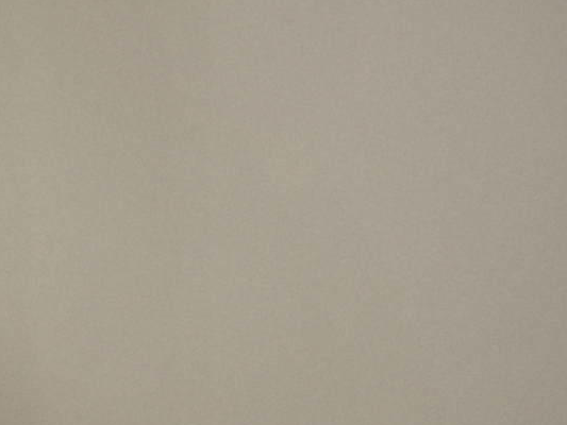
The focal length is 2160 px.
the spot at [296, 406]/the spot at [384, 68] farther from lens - the spot at [296, 406]
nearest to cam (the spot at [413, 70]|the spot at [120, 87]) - the spot at [413, 70]
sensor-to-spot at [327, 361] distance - 236 mm
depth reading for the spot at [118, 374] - 269 mm
